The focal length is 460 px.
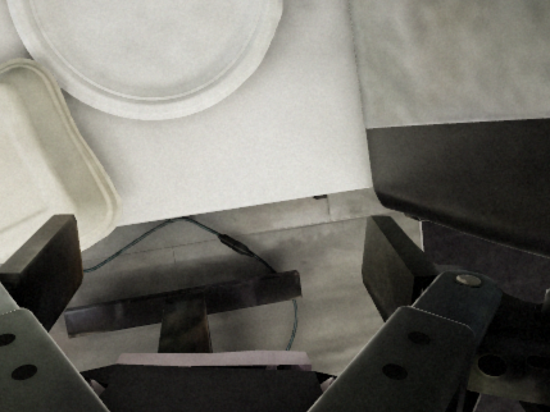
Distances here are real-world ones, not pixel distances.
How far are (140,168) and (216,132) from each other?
7.6 centimetres

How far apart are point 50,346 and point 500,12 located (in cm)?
25.4

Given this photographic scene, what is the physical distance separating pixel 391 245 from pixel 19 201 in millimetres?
289

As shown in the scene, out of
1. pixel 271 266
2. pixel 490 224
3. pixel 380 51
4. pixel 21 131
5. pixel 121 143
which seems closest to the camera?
pixel 490 224

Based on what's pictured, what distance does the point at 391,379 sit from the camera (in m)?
0.061

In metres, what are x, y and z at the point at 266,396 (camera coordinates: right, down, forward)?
(-0.001, 0.027, 0.066)

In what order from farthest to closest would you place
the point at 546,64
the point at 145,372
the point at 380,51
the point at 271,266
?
the point at 271,266 > the point at 380,51 > the point at 546,64 > the point at 145,372

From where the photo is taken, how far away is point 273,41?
41.2 centimetres

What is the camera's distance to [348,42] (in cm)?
42.5

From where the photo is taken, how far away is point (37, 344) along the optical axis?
64 mm

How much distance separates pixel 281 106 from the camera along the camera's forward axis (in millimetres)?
422

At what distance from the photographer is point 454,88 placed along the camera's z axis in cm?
28.7

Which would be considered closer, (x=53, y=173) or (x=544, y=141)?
(x=544, y=141)

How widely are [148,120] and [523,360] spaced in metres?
0.365

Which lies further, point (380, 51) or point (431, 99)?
point (380, 51)

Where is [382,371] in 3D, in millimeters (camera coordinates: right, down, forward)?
(14, 22, 62)

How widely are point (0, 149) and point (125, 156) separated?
4.35 inches

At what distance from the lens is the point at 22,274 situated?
0.096 m

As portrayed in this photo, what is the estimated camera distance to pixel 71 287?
12.5 centimetres

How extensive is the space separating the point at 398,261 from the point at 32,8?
376 millimetres

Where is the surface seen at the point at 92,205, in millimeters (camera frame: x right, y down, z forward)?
(-139, -1, 341)

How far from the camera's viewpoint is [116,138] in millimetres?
399
